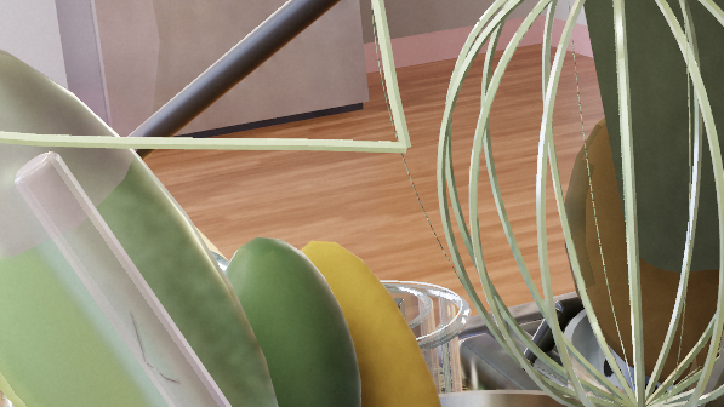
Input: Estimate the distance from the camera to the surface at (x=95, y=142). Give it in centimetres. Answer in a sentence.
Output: The camera's distance to the surface at (x=95, y=142) comes out to 28.9 centimetres.
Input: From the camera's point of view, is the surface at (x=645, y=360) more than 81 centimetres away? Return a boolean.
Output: False
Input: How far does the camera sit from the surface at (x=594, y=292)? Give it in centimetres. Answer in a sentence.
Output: Relative to the camera, the surface at (x=594, y=292) sits at a depth of 46.6 centimetres.
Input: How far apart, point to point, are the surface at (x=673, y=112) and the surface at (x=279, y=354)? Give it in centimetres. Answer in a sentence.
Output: The distance of the surface at (x=673, y=112) from the surface at (x=279, y=354) is about 12.2 centimetres.
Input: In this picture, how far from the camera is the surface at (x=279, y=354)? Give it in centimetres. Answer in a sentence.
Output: The depth of the surface at (x=279, y=354) is 36.7 centimetres.
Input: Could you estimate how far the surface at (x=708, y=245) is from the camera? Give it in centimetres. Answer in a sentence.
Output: From the look of it, the surface at (x=708, y=245) is 42.9 centimetres from the camera.
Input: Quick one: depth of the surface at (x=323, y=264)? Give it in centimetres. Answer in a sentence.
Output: The surface at (x=323, y=264) is at a depth of 40.2 centimetres.
